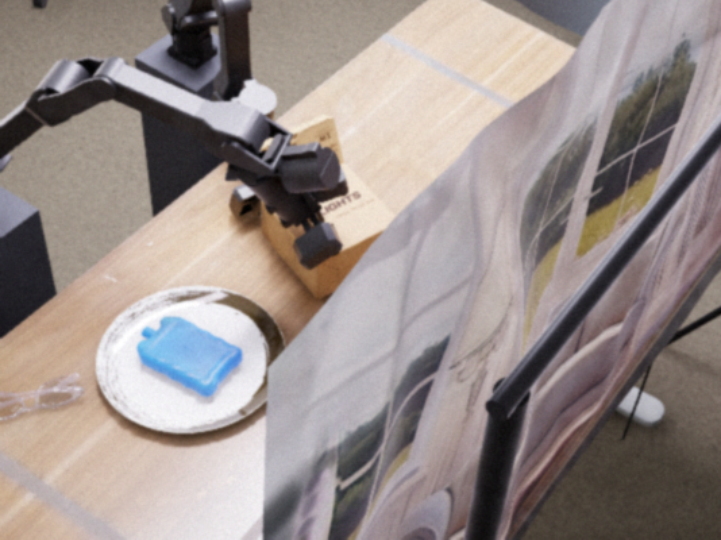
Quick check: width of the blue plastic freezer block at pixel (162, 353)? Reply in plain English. The real width of the blue plastic freezer block at pixel (162, 353) is roughly 0.09 meters.
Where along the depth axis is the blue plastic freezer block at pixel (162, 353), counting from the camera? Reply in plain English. The range from the camera to the blue plastic freezer block at pixel (162, 353) is 1.79 meters.
